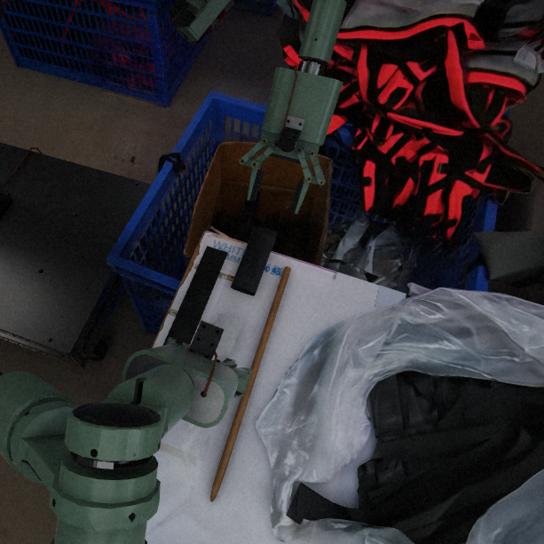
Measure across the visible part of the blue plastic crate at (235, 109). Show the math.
Actual size ≈ 65.3 cm
Opposite edges: (130, 298), (237, 97)
Size in the image = sqrt((237 - 130)^2 + (298 - 97)^2) = 228 px
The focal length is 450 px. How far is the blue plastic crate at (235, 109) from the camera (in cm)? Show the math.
Depth = focal length * actual size / size in the image = 450 * 65.3 / 228 = 128.9 cm
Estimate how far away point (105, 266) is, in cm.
117.8
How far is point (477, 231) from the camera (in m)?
1.104
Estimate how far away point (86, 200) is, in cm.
129.0
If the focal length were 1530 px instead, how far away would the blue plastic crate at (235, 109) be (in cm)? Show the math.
Depth = focal length * actual size / size in the image = 1530 * 65.3 / 228 = 438.2 cm
